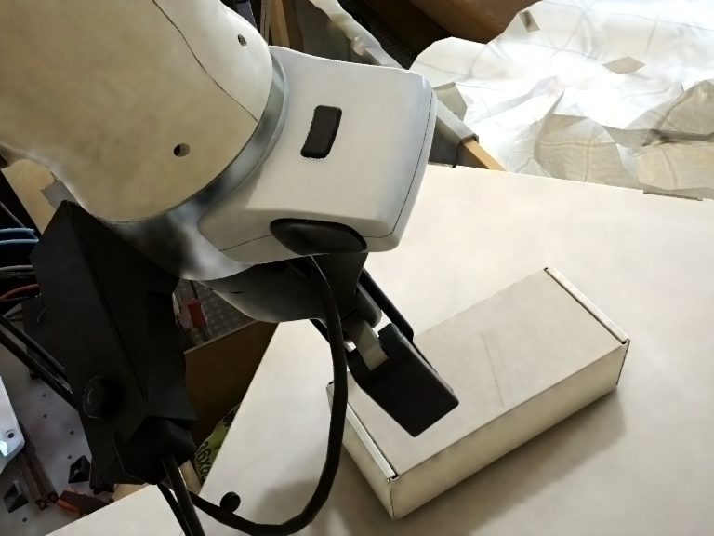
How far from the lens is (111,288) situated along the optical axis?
324mm

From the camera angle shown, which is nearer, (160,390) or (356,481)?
(160,390)

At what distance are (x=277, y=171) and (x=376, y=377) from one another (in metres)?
0.107

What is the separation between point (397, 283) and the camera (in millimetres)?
606

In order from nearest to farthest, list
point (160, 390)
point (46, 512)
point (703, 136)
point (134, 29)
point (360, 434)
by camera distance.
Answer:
point (134, 29) < point (160, 390) < point (360, 434) < point (46, 512) < point (703, 136)

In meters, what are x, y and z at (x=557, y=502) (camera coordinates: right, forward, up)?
(0.118, 0.478, -0.138)

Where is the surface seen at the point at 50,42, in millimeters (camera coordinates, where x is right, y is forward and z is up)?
(-79, 211, 58)

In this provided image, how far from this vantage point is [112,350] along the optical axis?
0.307 m

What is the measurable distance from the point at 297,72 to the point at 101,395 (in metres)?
0.136

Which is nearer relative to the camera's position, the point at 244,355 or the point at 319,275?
the point at 319,275

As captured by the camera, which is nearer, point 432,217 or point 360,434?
point 360,434

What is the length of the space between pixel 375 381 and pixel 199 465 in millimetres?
351

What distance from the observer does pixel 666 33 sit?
5.620 feet

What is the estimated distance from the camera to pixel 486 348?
1.622ft

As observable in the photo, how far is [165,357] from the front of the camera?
30.4 cm

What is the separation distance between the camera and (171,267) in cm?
30.3

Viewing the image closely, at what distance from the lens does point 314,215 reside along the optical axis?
0.864 ft

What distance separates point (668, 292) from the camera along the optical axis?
57.8cm

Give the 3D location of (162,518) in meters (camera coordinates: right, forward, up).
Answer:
(-0.197, 0.825, -0.254)

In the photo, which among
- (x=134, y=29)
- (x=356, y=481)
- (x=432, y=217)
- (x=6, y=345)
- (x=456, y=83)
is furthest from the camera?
(x=456, y=83)

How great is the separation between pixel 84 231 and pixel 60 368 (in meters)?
0.109

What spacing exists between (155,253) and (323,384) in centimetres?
27.5

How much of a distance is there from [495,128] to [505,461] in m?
1.140
